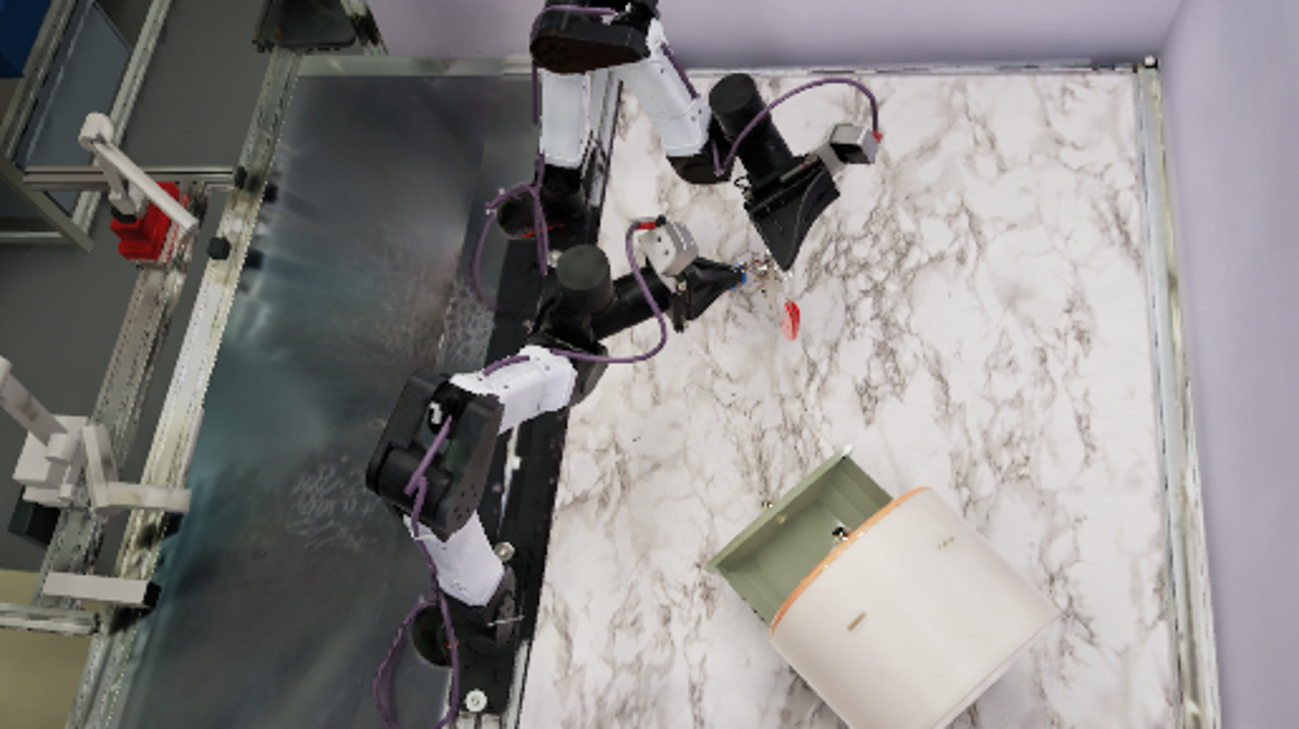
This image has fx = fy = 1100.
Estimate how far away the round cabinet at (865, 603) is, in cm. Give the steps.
True size ≈ 22.6 cm
Edges: (795, 670), (960, 514)
Size in pixels = √((960 - 795)² + (670 - 514)²) = 227 px
Distance from the camera = focal length · true size / size in pixels = 1100 · 22.6 / 227 = 109.5 cm
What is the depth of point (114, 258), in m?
2.730
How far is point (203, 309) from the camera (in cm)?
164.8
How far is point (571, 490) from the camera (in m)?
1.403
